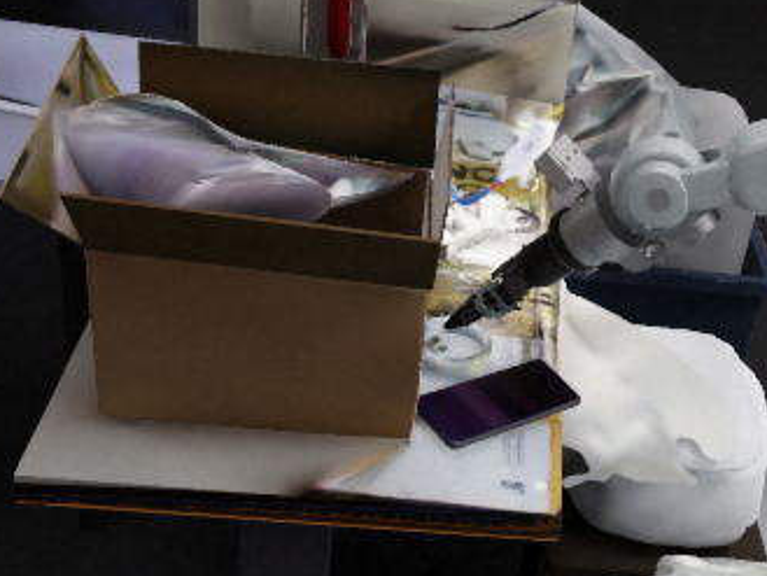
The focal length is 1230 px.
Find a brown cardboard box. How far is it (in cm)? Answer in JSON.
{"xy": [348, 350], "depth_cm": 114.4}
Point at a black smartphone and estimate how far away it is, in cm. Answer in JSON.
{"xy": [462, 411], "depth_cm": 124.8}
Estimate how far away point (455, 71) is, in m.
1.394
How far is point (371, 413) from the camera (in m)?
1.189
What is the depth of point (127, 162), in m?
1.099
